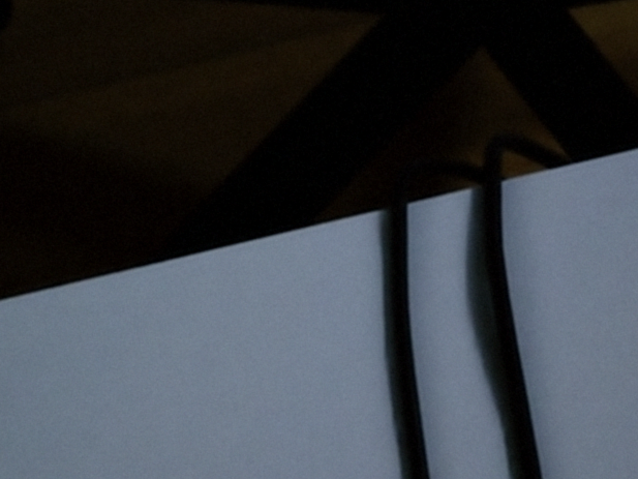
the cords seen at column 505, row 329 distance to camera (m) = 0.79
the spot at column 160, row 446-the spot at column 285, row 223 closer to camera = spot at column 160, row 446
further back: the spot at column 171, row 360 or the spot at column 597, row 13 = spot at column 597, row 13
the cords seen at column 505, row 329 to the spot at column 285, row 223 straight line (m) = 0.97
measured depth of the spot at column 413, row 338 (m) = 0.81
the spot at column 222, row 4 depth (m) = 2.02
range to the spot at column 194, row 152 (m) = 1.95
Euclidean the spot at column 597, row 13–the spot at column 160, row 446 (m) = 1.18
